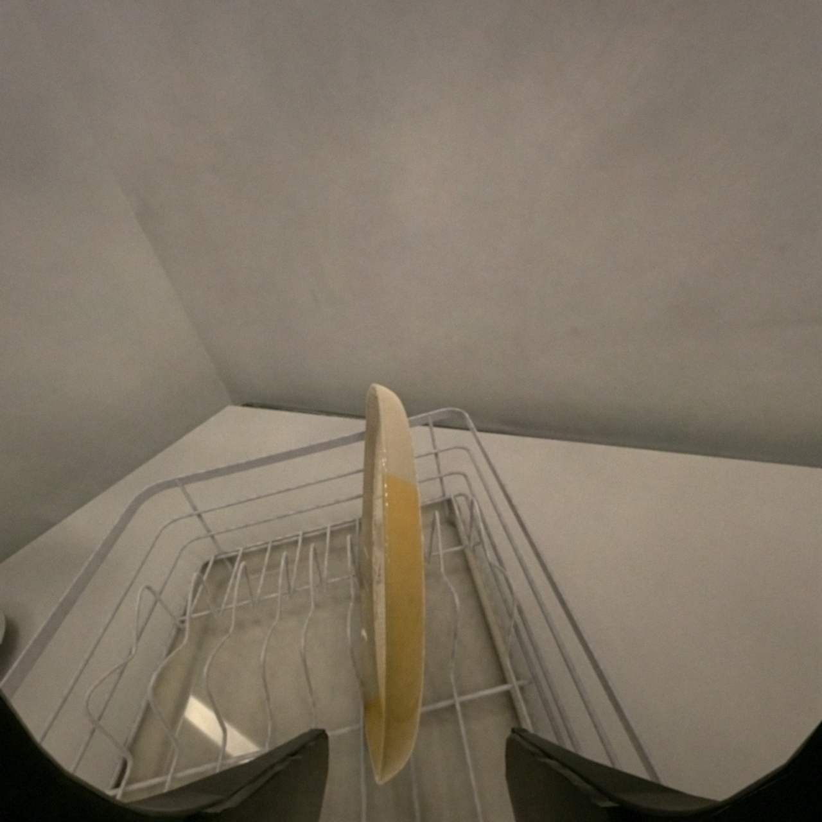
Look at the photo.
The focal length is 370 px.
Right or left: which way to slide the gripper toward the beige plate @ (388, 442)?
Left.
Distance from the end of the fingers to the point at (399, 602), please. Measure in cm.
3.7cm.
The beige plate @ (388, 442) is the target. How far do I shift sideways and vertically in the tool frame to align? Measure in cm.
1.1cm left and 6.2cm up.
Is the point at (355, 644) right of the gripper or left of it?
Left.
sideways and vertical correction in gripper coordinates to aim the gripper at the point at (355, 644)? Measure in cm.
4.8cm left and 14.5cm down.
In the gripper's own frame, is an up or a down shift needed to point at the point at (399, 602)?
Up.
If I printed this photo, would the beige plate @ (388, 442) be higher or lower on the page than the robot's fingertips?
Higher.
